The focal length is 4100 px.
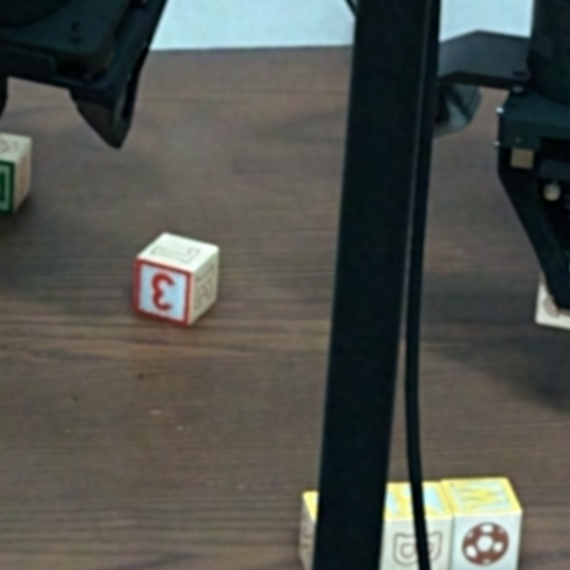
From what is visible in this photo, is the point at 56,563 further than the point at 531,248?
No

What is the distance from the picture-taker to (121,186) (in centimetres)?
207.2

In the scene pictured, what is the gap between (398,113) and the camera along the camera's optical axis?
53.72 inches

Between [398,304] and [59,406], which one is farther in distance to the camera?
[59,406]

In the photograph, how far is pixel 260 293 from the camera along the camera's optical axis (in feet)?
6.476

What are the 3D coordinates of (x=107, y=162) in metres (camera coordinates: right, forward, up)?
(-0.091, 2.097, 0.063)

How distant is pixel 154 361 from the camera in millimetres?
1904

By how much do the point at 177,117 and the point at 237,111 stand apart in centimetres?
3.3

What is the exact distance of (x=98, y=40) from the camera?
175.3 centimetres

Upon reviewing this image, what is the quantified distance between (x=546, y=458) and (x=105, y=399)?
0.202m

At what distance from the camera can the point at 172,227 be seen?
6.670 ft

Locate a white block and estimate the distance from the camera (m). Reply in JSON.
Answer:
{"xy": [172, 268], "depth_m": 1.928}

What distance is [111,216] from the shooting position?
204.0cm

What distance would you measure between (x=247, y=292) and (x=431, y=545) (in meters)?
0.273

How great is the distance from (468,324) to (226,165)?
20.3 centimetres

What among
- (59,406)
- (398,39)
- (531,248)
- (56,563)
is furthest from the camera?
(531,248)

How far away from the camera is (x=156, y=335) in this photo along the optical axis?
75.91 inches

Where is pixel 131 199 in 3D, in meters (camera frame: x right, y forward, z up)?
(-0.077, 2.058, 0.043)
